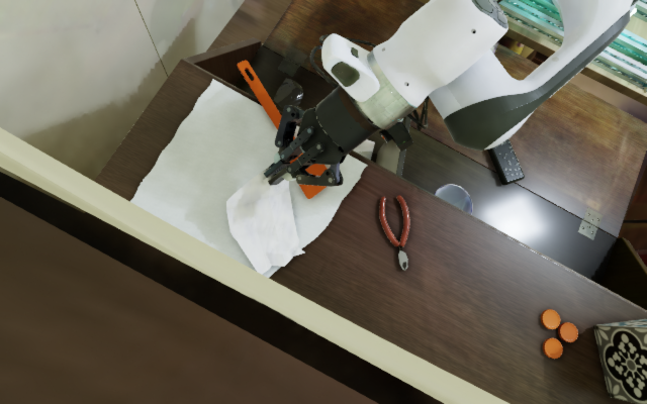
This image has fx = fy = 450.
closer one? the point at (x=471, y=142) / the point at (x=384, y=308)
It looks like the point at (x=471, y=142) is nearer.

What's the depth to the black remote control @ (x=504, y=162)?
It's roughly 106.5 centimetres from the lens.

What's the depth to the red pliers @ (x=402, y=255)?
About 73.5 centimetres.

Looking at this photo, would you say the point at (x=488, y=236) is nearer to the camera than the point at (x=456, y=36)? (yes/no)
No.

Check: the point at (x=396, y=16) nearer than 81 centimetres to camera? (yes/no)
No.

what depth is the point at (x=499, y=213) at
105.8 centimetres from the camera.

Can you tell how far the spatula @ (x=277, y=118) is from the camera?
Approximately 76.1 centimetres.

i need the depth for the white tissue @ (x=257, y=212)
Close to 69.8 centimetres.

